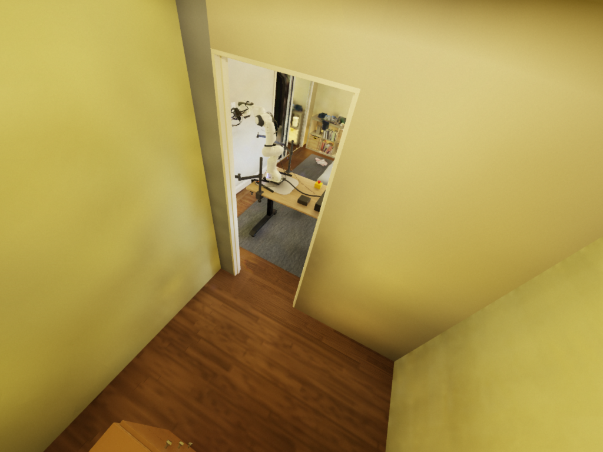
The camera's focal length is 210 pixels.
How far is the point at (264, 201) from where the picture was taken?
About 3.54 meters.
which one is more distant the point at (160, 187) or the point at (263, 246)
The point at (263, 246).
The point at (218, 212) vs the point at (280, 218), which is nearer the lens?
The point at (218, 212).
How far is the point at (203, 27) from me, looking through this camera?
About 1.02 meters.
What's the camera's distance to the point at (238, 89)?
About 2.68 meters.
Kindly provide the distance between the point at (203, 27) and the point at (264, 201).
About 2.59 meters.
